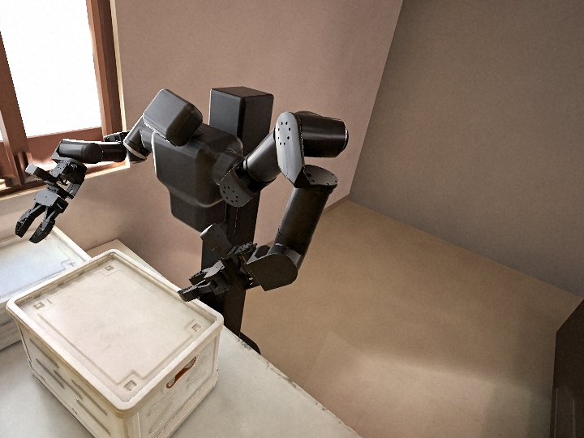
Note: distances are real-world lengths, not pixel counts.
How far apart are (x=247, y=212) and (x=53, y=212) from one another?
64.3cm

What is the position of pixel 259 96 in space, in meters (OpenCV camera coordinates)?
(-0.101, -0.381, 1.046)

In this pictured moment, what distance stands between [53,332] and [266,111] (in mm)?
881

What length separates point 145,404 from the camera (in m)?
0.731

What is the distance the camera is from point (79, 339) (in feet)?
2.609

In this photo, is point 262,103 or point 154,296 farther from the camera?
point 262,103

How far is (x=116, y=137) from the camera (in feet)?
4.196

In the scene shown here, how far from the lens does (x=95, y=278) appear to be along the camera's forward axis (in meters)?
0.982

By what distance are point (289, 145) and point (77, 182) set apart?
86.6cm

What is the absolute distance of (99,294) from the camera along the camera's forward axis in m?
0.931

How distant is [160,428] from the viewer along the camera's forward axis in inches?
33.02

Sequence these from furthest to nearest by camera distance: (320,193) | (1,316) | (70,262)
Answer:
(70,262), (1,316), (320,193)

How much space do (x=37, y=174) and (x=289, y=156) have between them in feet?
2.685

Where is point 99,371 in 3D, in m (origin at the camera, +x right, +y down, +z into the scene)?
(-0.450, 0.358, 0.740)

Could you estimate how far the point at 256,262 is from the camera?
2.277ft

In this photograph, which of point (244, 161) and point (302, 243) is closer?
point (302, 243)

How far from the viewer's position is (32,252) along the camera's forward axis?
45.93 inches

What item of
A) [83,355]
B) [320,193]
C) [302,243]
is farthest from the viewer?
[83,355]

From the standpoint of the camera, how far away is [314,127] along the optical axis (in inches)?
23.72

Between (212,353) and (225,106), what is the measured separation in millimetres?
742

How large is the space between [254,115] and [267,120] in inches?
3.01

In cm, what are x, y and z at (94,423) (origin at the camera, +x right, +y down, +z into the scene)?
(-50.7, 52.7, 81.2)

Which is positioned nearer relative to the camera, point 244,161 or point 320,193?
point 320,193
